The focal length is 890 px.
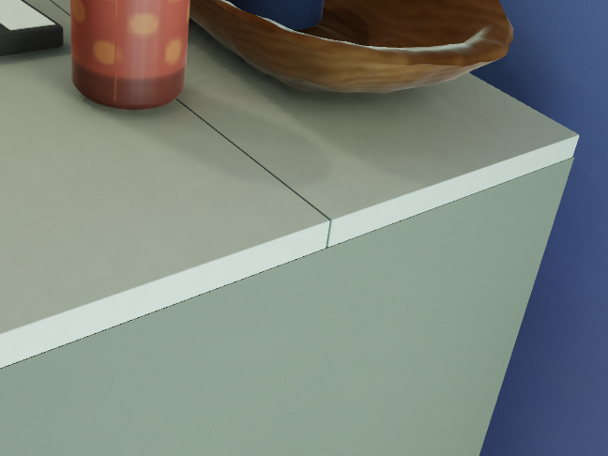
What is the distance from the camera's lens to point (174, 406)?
465 millimetres

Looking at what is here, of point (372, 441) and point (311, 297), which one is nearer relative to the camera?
point (311, 297)

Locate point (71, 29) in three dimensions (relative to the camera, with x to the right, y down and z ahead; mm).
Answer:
(-132, -114, 531)

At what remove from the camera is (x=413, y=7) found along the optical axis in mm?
657

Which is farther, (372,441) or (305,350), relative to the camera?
(372,441)

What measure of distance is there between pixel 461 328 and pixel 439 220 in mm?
123

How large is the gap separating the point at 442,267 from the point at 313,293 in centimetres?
11.4

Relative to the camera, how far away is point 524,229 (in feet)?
2.021

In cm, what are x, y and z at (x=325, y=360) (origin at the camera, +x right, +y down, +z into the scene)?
(1.3, 7.9, 53.4)

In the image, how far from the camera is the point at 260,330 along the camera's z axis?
479 mm

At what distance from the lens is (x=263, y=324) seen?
477 millimetres

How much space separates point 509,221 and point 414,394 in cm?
14.3

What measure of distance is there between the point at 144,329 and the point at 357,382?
191mm

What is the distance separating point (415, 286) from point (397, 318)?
24 mm

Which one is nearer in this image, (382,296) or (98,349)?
(98,349)

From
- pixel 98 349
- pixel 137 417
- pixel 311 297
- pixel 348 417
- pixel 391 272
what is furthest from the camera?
pixel 348 417

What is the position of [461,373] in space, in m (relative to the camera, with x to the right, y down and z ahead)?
(0.119, 0.111, 0.666)

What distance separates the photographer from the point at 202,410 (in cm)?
48.1

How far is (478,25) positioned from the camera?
58.5cm

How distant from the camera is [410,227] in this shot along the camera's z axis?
52.1 cm

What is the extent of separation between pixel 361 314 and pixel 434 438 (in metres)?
0.208

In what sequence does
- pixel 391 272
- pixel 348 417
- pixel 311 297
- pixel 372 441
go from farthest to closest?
pixel 372 441
pixel 348 417
pixel 391 272
pixel 311 297

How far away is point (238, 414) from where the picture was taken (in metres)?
0.505
